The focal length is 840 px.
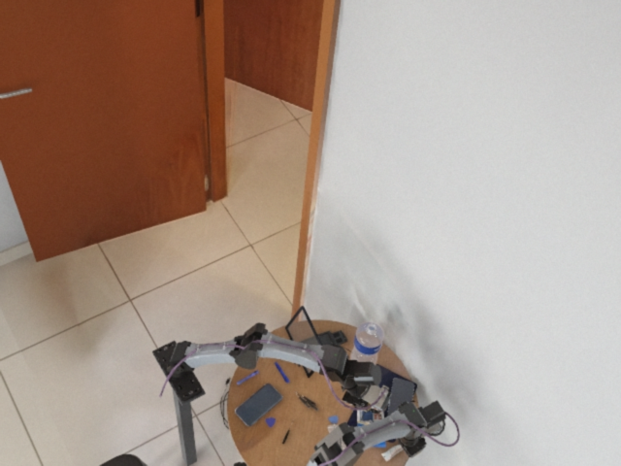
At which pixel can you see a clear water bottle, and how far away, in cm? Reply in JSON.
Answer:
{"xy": [364, 338], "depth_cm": 253.0}

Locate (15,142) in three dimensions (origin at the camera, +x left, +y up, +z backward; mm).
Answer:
(1102, 338, -3141)

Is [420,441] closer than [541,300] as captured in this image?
No

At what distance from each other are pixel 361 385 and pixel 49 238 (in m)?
1.84

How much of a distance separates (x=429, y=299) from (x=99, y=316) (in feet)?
5.76

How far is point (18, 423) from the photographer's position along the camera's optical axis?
10.901 ft

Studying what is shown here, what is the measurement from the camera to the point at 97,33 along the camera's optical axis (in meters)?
2.91

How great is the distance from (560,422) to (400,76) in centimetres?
92.8

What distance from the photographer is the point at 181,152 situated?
11.774 ft

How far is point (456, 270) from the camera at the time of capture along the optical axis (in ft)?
7.18

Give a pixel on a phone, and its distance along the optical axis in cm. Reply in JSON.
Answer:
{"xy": [271, 394], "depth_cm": 262.6}

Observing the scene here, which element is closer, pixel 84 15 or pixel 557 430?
pixel 557 430

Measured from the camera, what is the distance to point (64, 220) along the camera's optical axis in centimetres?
361.1

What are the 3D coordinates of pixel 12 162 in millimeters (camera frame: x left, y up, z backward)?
(1139, 269, -3216)

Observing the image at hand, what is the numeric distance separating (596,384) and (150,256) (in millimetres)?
2392

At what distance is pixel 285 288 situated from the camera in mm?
3768

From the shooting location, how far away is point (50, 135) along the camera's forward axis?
3.19 m

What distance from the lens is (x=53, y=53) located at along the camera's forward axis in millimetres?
2899

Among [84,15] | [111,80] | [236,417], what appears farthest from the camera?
[111,80]
